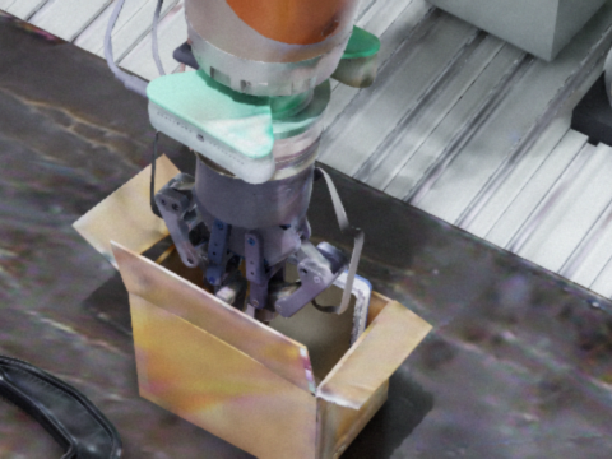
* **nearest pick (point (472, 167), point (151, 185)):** Point (151, 185).
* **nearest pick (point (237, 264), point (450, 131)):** Point (237, 264).
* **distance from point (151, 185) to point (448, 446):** 0.3 meters.
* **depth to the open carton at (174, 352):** 1.7 meters.
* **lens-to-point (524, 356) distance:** 1.8 meters.
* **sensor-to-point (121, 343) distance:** 1.8 meters.
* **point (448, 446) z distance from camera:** 1.7 meters.
